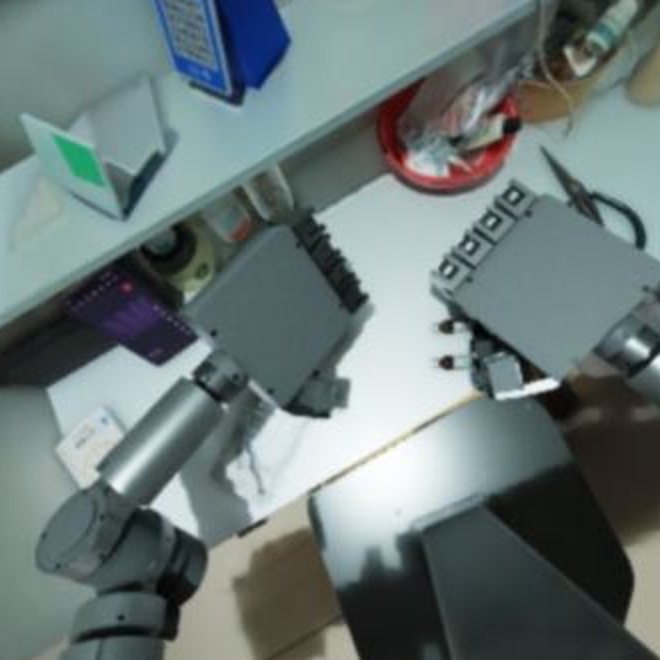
[request] The dark purple smartphone at (93, 305) or the spot at (27, 417), farther from camera?
[reply] spot at (27, 417)
[request] how far is it the dark purple smartphone at (93, 305) to the spot at (169, 583)
Give it in centimetres. Just the number.
[reply] 29.2
[request] Find the difference in distance from the camera, the spot at (569, 381) versus the spot at (223, 27). Give it in centimetres. Just the number.
[reply] 88.0
[request] From the spot at (11, 63), how far is the spot at (223, 27) in centimetres? Just the number.
[reply] 18.2
